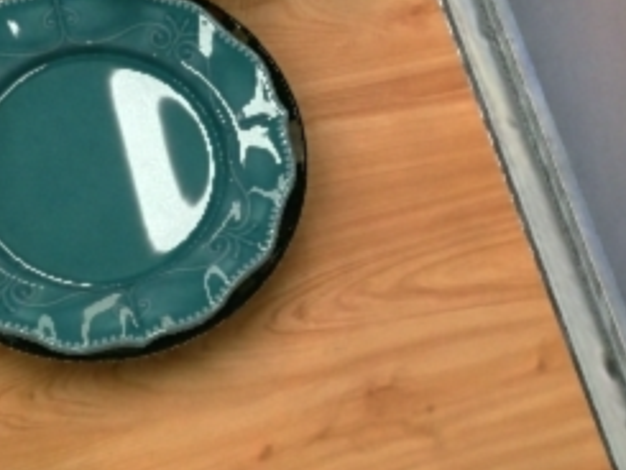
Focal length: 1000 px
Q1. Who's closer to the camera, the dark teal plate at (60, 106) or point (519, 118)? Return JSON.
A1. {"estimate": "dark teal plate at (60, 106)"}

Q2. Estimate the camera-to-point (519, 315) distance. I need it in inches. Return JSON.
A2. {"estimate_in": 22.0}

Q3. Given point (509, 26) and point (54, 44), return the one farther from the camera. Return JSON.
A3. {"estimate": "point (509, 26)"}

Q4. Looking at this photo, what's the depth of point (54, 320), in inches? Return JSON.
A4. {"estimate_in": 19.1}

